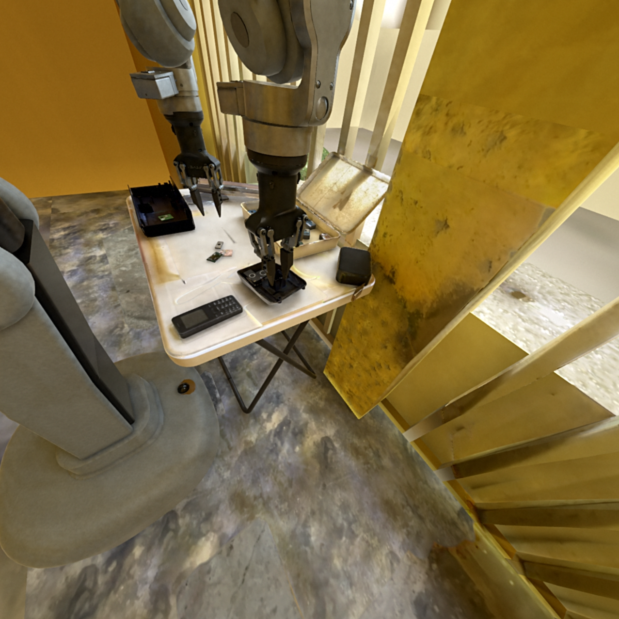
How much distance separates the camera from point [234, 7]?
0.167 m
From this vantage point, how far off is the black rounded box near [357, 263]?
0.546 m
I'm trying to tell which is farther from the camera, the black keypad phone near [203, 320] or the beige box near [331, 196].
the beige box
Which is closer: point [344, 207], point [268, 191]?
point [268, 191]
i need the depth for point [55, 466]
0.636 m
